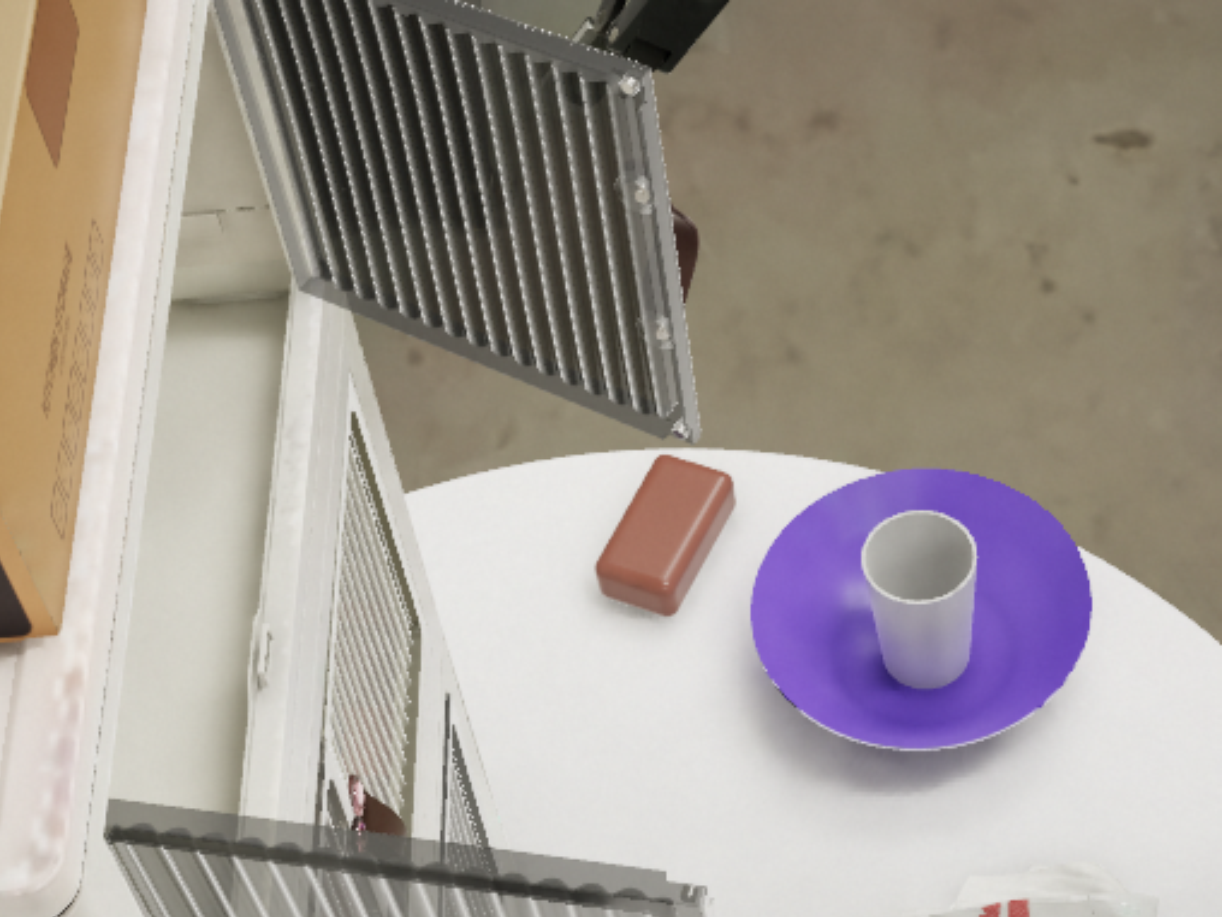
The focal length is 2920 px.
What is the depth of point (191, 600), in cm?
120.5
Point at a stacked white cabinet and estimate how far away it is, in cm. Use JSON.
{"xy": [453, 814], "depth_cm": 152.6}
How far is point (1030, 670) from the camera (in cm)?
172.5
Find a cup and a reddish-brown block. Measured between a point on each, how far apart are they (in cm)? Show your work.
Cup: pixel (922, 612), depth: about 167.2 cm
Reddish-brown block: pixel (648, 561), depth: about 179.8 cm
Difference across the image: about 15.2 cm
Depth difference = 179.8 - 167.2 = 12.6 cm
Straight-line distance = sqrt(difference across the image^2 + depth difference^2) = sqrt(15.2^2 + 12.6^2) = 19.7 cm
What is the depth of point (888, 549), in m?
1.719
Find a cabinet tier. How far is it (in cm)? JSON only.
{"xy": [378, 684], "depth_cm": 136.0}
